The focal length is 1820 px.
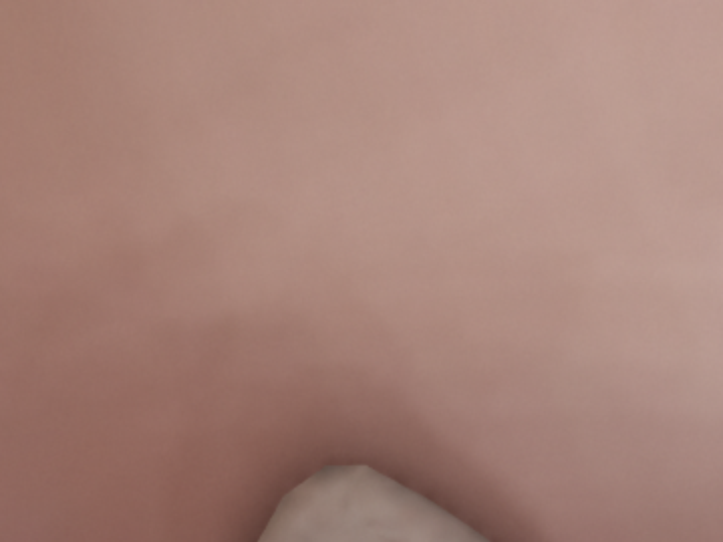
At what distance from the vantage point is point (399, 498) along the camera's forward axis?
0.126 m

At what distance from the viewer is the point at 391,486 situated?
0.416ft

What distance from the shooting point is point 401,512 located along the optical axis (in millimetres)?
125

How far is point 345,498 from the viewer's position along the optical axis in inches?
4.88

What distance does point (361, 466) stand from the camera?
0.417 ft

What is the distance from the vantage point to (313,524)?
0.123m

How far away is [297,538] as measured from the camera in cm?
12.3

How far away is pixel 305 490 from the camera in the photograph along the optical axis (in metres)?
0.125
